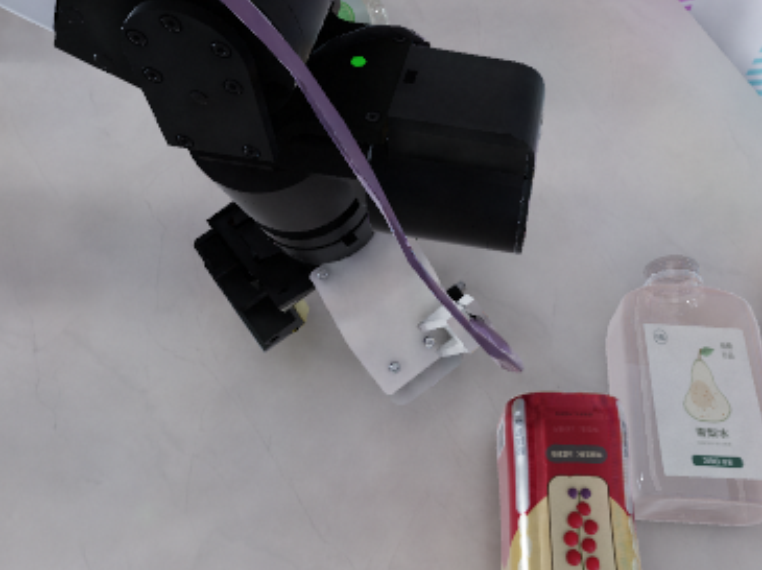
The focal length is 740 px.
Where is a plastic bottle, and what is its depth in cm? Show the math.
Location: (685, 381)
Opposite edges: (666, 269), (717, 524)
Apparent size = √((717 − 666)² + (524 − 269)²) = 260 px
Physical size ≈ 14.7 cm
Distance = focal length × physical size / apparent size = 740 × 14.7 / 260 = 41.8 cm
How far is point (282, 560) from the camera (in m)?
0.38
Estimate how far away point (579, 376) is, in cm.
45.8
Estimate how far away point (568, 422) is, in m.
0.37
